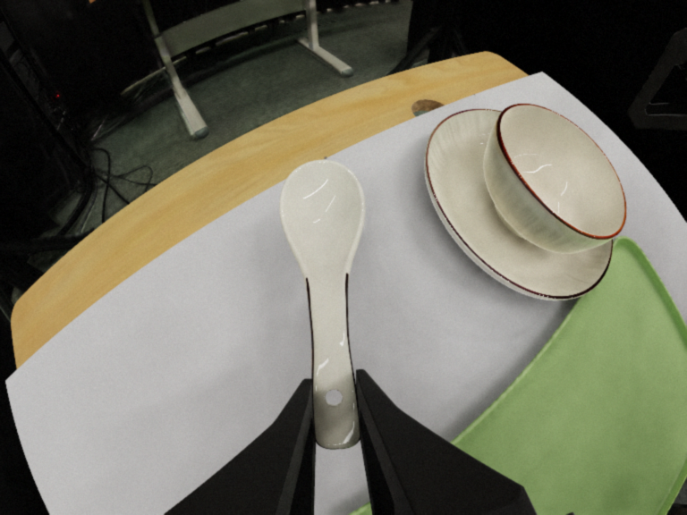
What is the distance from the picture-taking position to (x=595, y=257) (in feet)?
0.612

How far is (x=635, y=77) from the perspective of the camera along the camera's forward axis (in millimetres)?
580

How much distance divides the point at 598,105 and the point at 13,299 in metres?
2.646

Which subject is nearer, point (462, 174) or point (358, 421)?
point (358, 421)

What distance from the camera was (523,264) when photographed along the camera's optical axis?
0.648 feet

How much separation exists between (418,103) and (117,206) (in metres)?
1.183

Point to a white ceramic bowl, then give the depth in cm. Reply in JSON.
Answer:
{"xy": [535, 173], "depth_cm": 21.4}

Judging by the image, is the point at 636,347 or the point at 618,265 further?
the point at 618,265

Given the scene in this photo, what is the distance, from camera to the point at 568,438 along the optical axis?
0.481 feet

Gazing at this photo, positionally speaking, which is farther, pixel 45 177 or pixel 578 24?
pixel 45 177

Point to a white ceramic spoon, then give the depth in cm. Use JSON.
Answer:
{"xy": [326, 252], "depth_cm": 14.3}

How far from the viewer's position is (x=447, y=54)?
3.766 ft

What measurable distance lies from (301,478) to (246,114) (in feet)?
4.381

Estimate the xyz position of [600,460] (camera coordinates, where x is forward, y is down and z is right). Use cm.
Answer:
(13.4, 15.7, 19.8)

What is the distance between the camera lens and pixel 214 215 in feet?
0.802

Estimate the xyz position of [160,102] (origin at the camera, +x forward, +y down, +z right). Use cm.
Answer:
(123.8, -81.1, -95.6)

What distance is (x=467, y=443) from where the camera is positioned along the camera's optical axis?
0.152 m

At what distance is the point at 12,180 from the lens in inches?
24.61

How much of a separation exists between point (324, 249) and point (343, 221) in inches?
0.72
